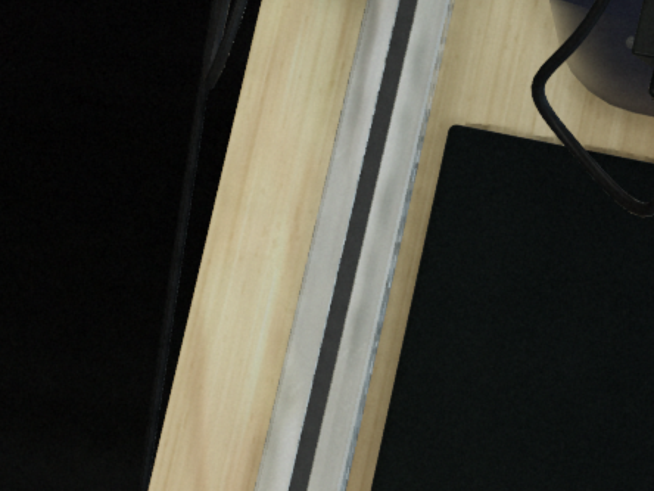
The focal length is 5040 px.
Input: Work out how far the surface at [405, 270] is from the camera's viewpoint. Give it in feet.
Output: 7.5
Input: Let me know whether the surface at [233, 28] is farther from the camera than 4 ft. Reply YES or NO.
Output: YES.
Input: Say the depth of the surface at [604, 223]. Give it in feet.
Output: 7.5
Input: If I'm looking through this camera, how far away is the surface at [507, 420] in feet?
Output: 7.4
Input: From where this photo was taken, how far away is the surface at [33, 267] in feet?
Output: 10.1
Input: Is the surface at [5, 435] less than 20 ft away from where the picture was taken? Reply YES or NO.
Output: YES.
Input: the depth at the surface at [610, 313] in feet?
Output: 7.5
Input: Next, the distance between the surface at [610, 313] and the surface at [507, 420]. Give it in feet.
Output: 0.2
